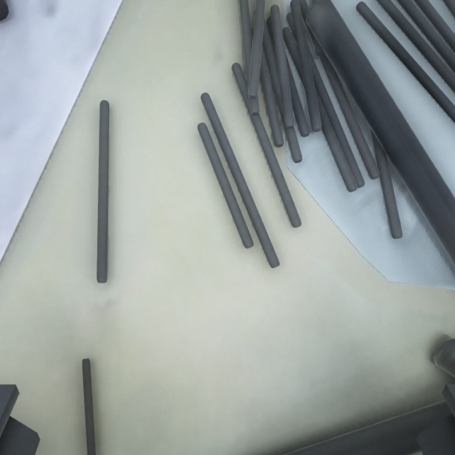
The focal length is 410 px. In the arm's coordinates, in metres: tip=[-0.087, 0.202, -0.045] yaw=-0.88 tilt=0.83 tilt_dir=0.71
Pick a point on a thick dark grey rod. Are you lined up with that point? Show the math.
Thick dark grey rod: pixel (359, 72)
Where the gripper would land, going straight down: (223, 347)
Offset right in the image ≈ 0.049 m
Offset up in the image ≈ 0.097 m
Image right, in the arm's axes = (cos(yaw), sin(yaw)) = (cos(-0.88), sin(-0.88)) = (0.637, -0.771)
Image up, in the arm's axes = (-sin(yaw), cos(yaw)) = (0.771, 0.637)
Move = offset right · image right + offset up · image up = 0.049 · (0.637, -0.771) + 0.097 · (0.771, 0.637) = (0.106, 0.024) m
Target = tip + move = (-0.087, 0.202) + (0.106, 0.024) = (0.019, 0.226) m
Length of the move = √(0.106² + 0.024²) = 0.109 m
Lined up (within 0.02 m)? 0.109 ≥ 0.02, so no
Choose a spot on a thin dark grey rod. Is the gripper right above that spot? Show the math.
Thin dark grey rod: pixel (104, 165)
Where the gripper would land, going straight down: (223, 347)
Offset right in the image ≈ -0.045 m
Offset up in the image ≈ 0.067 m
Image right, in the arm's axes = (cos(yaw), sin(yaw)) = (cos(-0.88), sin(-0.88)) = (0.637, -0.771)
Image up, in the arm's axes = (-sin(yaw), cos(yaw)) = (0.771, 0.637)
Move = offset right · image right + offset up · image up = -0.045 · (0.637, -0.771) + 0.067 · (0.771, 0.637) = (0.023, 0.077) m
Target = tip + move = (-0.087, 0.202) + (0.023, 0.077) = (-0.064, 0.279) m
Length of the move = √(0.023² + 0.077²) = 0.080 m
Lined up (within 0.02 m)? 0.080 ≥ 0.02, so no
